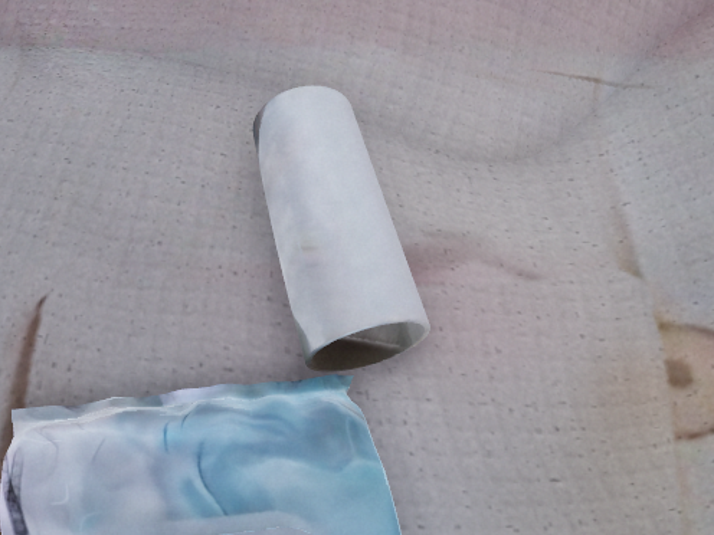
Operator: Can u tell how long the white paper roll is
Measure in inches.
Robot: Roughly 4.2 inches
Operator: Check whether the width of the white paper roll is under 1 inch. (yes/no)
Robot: No
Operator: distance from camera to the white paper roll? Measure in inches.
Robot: Roughly 6.2 inches
